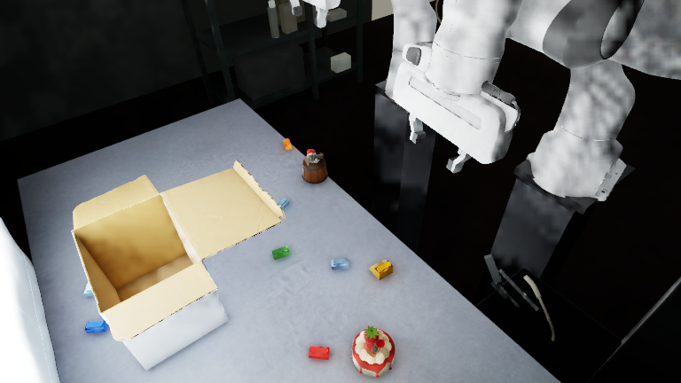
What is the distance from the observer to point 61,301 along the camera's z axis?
0.730 meters

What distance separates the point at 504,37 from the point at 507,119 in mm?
97

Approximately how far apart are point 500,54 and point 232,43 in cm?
201.6

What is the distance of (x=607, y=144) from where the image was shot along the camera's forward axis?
0.791 metres

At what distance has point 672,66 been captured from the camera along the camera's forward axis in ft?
2.037

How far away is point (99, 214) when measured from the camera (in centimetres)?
66.0

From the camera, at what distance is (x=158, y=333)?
23.79 inches

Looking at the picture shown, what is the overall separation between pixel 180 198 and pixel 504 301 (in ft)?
2.444

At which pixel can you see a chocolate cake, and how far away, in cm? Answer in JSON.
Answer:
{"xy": [312, 166], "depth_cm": 91.5}

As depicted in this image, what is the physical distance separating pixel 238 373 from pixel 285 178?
45.5 centimetres

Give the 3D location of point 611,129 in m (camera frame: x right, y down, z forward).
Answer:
(0.508, -0.116, 0.763)

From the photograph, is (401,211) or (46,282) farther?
(401,211)

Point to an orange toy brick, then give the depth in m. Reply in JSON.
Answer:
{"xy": [385, 269], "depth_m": 0.737}

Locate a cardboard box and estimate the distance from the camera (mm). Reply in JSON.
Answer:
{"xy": [194, 220], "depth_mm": 638}

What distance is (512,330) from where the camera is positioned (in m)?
0.898

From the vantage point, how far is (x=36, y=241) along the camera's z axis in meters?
0.837

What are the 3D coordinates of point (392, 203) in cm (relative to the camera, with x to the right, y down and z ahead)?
(18.3, 4.2, 143.4)

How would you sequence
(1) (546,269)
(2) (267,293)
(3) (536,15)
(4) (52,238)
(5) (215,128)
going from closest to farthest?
(3) (536,15) < (2) (267,293) < (4) (52,238) < (1) (546,269) < (5) (215,128)

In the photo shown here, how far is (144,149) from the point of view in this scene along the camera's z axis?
1.060 meters

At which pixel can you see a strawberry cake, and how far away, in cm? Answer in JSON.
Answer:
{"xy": [376, 355], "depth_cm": 59.7}

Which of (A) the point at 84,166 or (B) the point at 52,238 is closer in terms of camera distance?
(B) the point at 52,238
